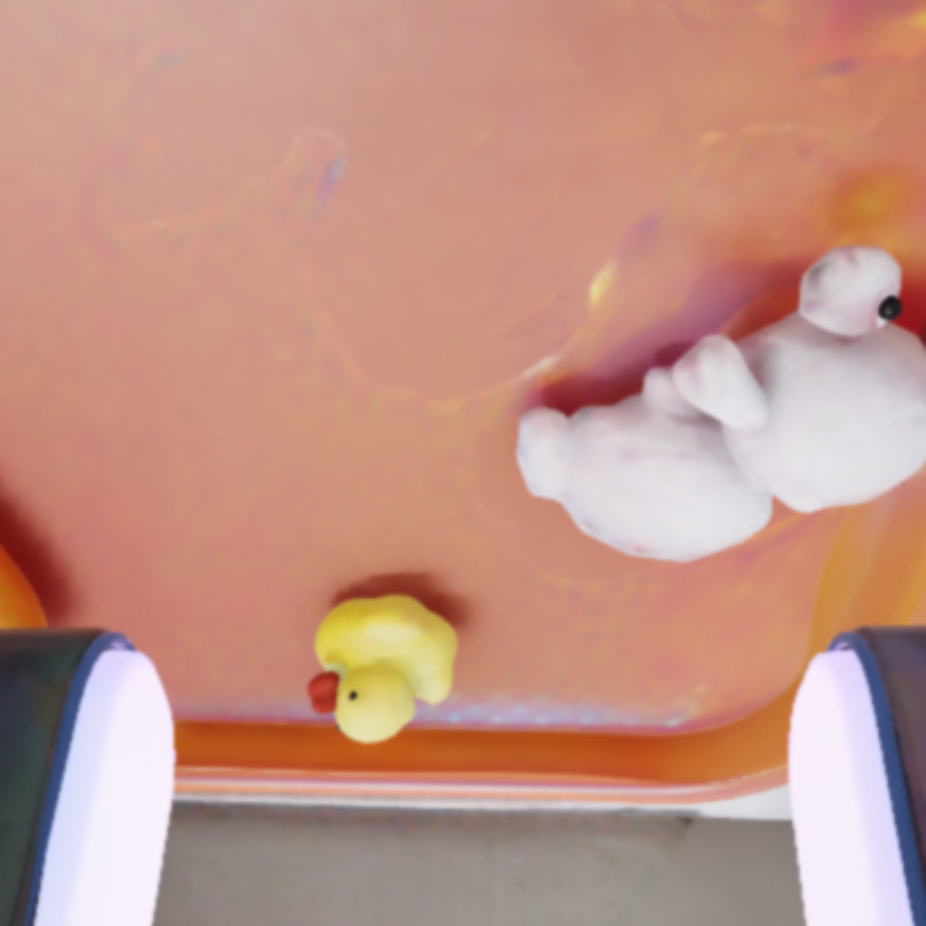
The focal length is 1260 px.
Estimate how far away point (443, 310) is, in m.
0.23
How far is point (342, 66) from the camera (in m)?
0.19
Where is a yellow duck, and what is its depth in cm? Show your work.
Position in the image: (380, 680)
Endpoints: (369, 742), (395, 596)
Apparent span = sqrt((395 - 369)^2 + (742 - 596)^2) = 148 px
Real span: about 3.1 cm
Distance = focal length * real span / apparent span = 1260 * 3.1 / 148 = 26.4 cm
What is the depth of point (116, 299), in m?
0.23
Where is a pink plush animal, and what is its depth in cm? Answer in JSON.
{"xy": [744, 443], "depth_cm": 21.4}
